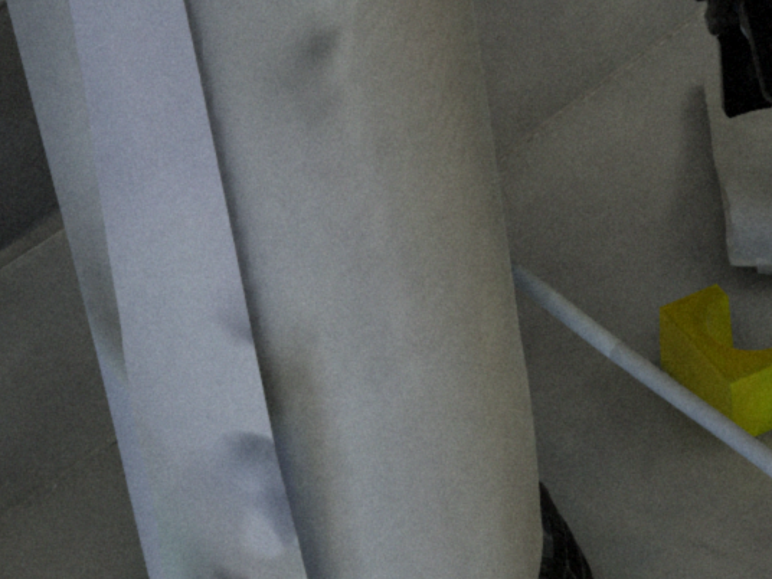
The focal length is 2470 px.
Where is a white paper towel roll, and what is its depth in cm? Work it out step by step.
Pixel: (186, 154)
Edge pixels: (79, 285), (499, 181)
Apparent size = sqrt((499 - 79)**2 + (285 - 181)**2) = 433 px
Real size ~ 13.6 cm
Distance from the camera = focal length * real size / apparent size = 2470 * 13.6 / 433 = 77.6 cm
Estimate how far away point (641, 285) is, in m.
1.10
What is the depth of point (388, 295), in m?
0.76
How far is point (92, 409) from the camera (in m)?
1.02
